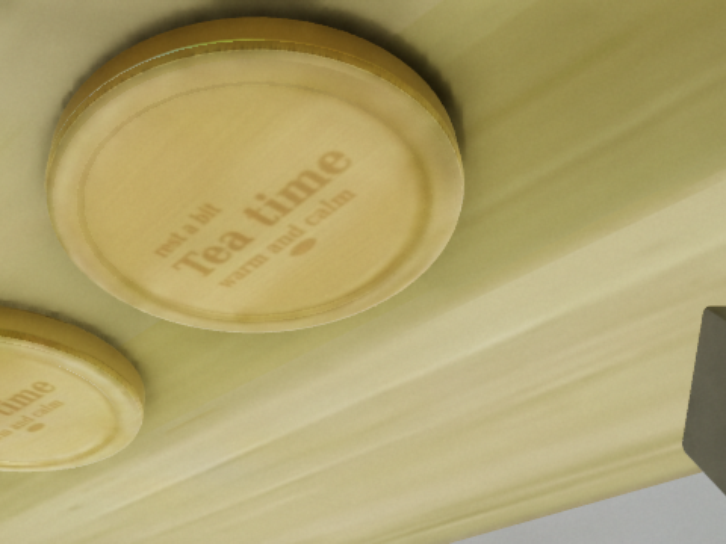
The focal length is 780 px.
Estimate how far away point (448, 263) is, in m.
0.17
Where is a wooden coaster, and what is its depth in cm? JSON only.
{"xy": [206, 201], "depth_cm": 14.0}
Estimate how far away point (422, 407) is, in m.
0.22
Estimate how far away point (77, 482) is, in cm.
26.1
